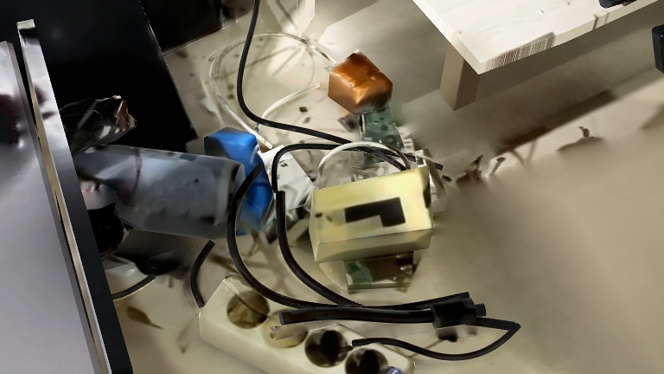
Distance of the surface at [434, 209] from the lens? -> 133 centimeters.
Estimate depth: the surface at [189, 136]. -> 138 centimeters.
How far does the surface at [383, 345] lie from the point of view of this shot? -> 119 centimeters.
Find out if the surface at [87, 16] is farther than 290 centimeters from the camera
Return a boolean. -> False
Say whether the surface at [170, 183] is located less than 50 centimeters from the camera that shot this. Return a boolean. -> False
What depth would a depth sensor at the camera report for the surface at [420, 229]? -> 127 centimeters.
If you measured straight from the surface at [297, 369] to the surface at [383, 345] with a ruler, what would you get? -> 8 centimeters.
